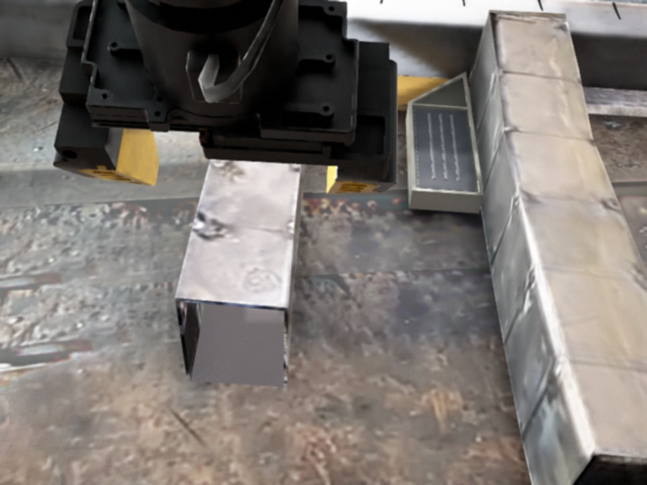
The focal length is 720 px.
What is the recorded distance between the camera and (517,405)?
1.031ft

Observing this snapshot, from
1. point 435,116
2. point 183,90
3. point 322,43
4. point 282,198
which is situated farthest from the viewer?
point 435,116

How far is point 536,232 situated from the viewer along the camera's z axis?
31.9 cm

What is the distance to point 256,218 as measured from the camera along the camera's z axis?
0.33m

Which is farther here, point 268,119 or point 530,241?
point 530,241

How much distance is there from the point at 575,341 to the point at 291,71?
0.15 m

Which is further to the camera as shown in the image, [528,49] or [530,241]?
[528,49]

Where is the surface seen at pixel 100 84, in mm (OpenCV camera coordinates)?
(-82, -58, 266)

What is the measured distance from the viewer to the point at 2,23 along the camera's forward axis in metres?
0.48

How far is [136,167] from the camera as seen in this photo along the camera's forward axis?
32.5cm

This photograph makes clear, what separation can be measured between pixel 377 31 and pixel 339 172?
0.733 feet

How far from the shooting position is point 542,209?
334 mm

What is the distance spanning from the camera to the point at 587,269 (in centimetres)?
30.3

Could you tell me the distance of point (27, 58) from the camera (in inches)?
19.76

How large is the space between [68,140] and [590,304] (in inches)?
8.50

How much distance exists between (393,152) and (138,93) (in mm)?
104

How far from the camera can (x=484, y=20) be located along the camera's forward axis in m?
0.47

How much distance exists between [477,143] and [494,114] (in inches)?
1.54

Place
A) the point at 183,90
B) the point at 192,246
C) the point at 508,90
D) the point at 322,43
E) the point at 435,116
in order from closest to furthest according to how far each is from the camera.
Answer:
the point at 183,90 < the point at 322,43 < the point at 192,246 < the point at 508,90 < the point at 435,116

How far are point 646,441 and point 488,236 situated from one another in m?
0.17

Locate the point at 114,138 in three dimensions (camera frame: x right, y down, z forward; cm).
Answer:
(-8.5, -4.2, 29.3)

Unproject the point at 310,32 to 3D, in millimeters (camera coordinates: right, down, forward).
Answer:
(-5, -81, 278)

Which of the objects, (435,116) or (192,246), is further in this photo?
(435,116)
